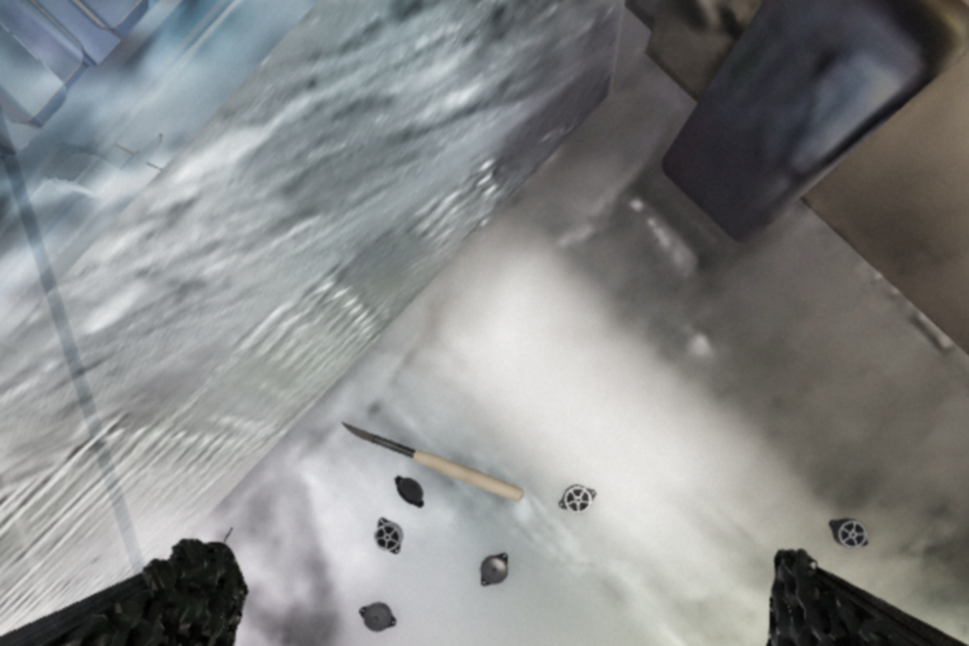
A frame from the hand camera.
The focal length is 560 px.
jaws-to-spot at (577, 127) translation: right by 4.3 centimetres, up by 7.0 centimetres, forward by 35.7 centimetres
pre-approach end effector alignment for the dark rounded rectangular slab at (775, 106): right by 13.5 centimetres, up by 8.0 centimetres
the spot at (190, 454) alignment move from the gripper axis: left by 17.3 centimetres, down by 8.9 centimetres
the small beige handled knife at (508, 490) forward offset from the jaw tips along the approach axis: 23.7 centimetres
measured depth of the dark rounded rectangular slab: 29.1 centimetres
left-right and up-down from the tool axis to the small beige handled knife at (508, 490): left by 0.1 centimetres, down by 14.7 centimetres
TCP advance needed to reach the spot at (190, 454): 18.3 centimetres
